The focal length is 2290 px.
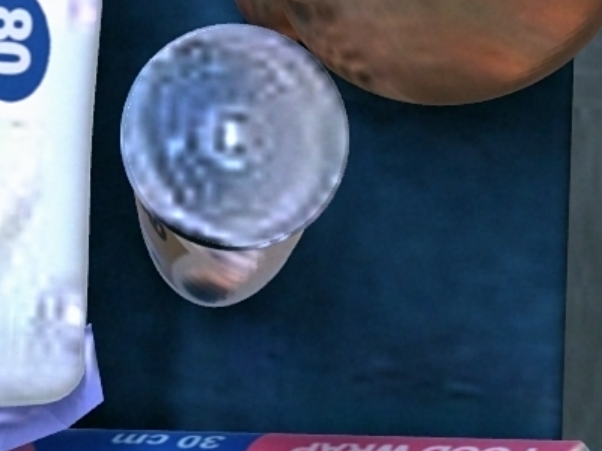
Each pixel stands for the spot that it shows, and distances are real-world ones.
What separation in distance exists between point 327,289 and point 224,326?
36 mm

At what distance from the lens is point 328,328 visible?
0.756m

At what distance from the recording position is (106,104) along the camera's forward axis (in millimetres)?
756

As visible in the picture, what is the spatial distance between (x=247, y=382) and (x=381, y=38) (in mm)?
132

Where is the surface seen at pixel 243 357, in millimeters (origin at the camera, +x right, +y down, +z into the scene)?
(-19, 43, 752)

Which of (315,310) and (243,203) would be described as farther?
(315,310)

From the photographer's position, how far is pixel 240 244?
58.9 cm

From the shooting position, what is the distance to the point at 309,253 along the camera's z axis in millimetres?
758

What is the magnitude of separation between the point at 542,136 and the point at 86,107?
6.96 inches

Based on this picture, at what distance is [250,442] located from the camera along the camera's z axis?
71.3cm

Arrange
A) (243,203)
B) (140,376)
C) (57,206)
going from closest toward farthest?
1. (243,203)
2. (57,206)
3. (140,376)

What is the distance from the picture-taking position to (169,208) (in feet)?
1.929

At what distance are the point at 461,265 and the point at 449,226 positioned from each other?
0.014 m

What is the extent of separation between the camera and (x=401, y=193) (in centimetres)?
76.4

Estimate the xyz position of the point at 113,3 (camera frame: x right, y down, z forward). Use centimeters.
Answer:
(-6.2, -7.4, 76.0)

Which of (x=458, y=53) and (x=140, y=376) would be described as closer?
(x=458, y=53)

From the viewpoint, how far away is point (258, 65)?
59.5 centimetres

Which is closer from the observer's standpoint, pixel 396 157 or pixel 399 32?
pixel 399 32

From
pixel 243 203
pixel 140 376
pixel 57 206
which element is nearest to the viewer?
pixel 243 203

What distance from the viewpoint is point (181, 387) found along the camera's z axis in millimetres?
748

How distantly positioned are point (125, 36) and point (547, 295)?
164 millimetres

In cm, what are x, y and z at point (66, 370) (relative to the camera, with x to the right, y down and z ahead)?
(-6.7, 4.2, 65.8)

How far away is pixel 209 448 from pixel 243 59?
16.1cm
